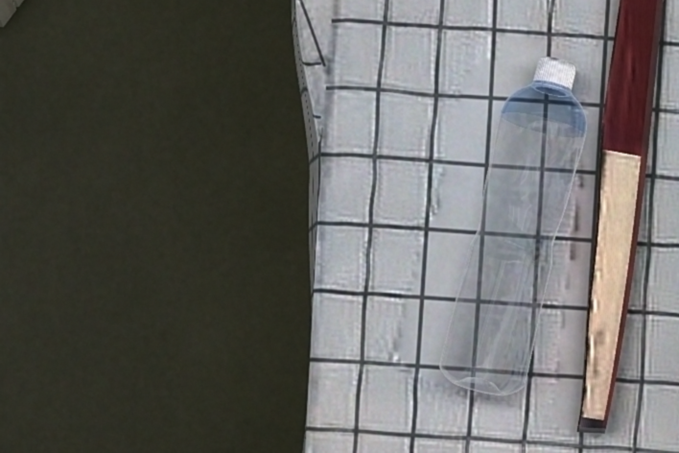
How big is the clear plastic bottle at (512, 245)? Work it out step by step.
True size ≈ 21.7 cm
Edges: (477, 391), (552, 82)
Size in the image = √((552 - 477)² + (391 - 82)²) = 318 px
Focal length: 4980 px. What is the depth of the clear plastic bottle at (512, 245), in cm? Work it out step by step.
Depth = focal length · true size / size in the image = 4980 · 21.7 / 318 = 339.8 cm
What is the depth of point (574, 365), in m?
3.409
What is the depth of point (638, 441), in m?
3.400
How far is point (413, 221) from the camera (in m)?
3.424
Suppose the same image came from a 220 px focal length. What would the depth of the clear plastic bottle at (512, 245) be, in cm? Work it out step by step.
Depth = focal length · true size / size in the image = 220 · 21.7 / 318 = 15.0 cm
